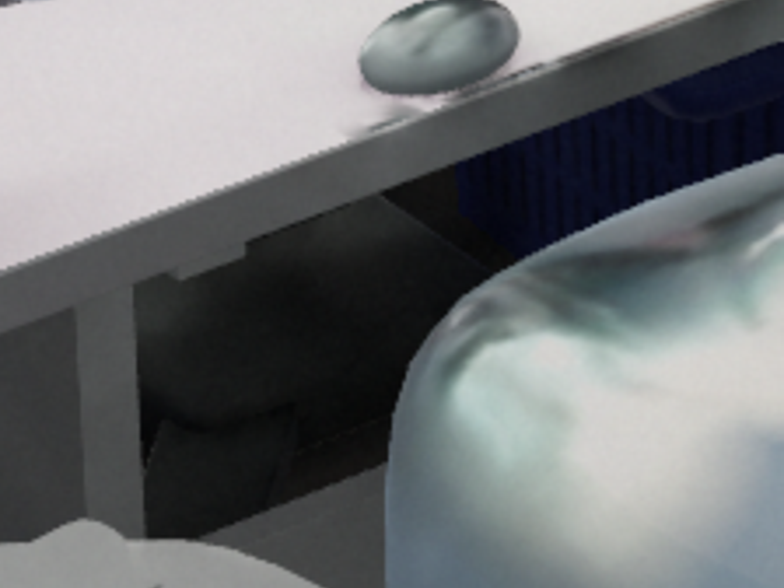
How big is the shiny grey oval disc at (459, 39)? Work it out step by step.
Real size ~ 9.4 cm
Edge pixels: (357, 65), (517, 25)
Size in the image = sqrt((517 - 357)**2 + (65 - 25)**2) = 165 px
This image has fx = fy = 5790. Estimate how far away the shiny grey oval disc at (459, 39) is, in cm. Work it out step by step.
Distance = focal length * real size / size in the image = 5790 * 9.4 / 165 = 329.9 cm
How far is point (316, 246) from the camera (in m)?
4.14
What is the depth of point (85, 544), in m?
2.84
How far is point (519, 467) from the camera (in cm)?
298.8
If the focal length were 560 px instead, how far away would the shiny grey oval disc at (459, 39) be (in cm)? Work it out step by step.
Distance = focal length * real size / size in the image = 560 * 9.4 / 165 = 31.9 cm
